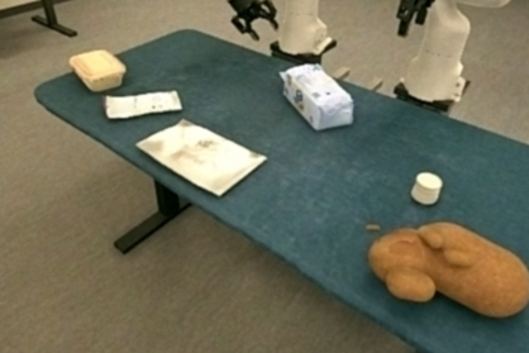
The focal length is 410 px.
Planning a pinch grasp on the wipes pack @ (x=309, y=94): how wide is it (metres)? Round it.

0.13

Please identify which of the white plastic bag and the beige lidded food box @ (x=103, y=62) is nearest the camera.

white plastic bag

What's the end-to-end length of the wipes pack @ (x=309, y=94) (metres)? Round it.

0.24

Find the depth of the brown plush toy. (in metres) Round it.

0.64

